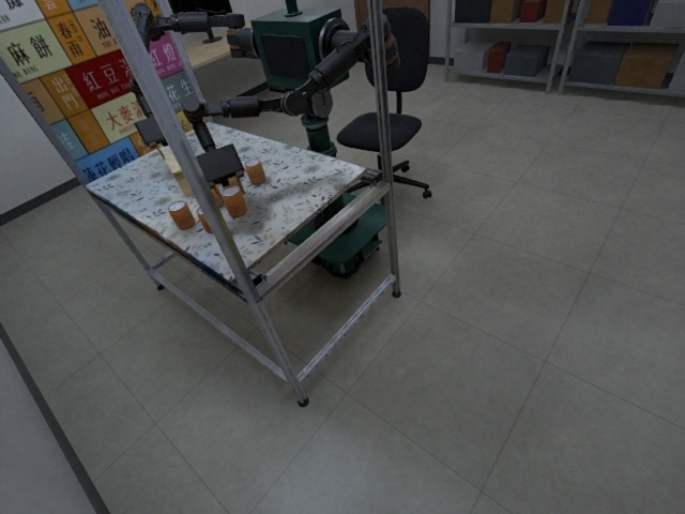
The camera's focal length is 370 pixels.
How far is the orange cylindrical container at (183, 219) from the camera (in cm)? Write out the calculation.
Real span ≈ 10.3 cm
Edges: (174, 202), (189, 229)
Apparent span = sqrt((189 - 174)^2 + (229 - 202)^2) = 31 px
Distance = focal length * real span / apparent span = 370 * 10.3 / 31 = 122.9 cm
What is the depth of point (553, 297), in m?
1.788
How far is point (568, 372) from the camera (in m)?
1.518
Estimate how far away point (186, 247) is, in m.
1.260
